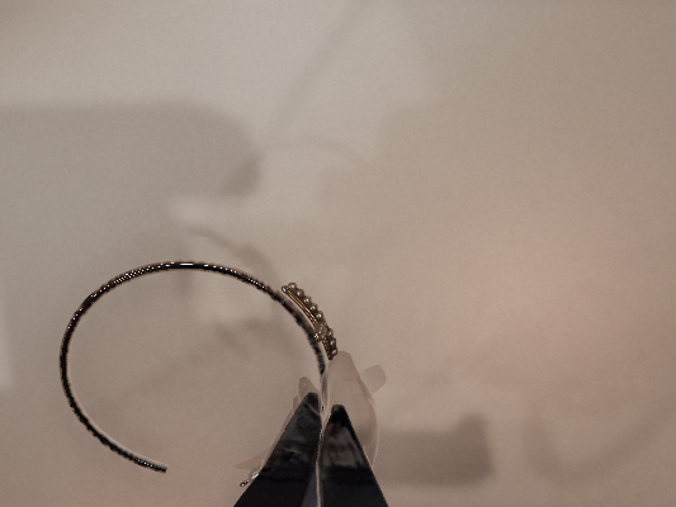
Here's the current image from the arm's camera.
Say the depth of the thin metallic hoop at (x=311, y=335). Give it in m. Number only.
0.108
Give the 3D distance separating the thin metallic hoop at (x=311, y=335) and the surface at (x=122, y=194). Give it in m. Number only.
0.078
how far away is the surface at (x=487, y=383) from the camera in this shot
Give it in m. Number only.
0.154
